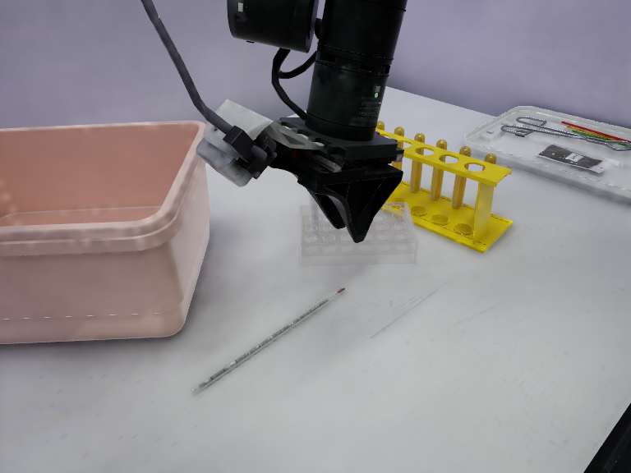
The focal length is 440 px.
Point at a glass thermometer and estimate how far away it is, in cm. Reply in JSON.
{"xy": [297, 319], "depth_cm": 42.6}
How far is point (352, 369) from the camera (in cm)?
38.3
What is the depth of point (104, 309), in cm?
38.4
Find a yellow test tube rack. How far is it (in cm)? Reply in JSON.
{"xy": [460, 219], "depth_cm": 55.2}
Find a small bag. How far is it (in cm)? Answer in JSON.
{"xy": [559, 151], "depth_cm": 66.2}
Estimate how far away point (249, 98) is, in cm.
85.1
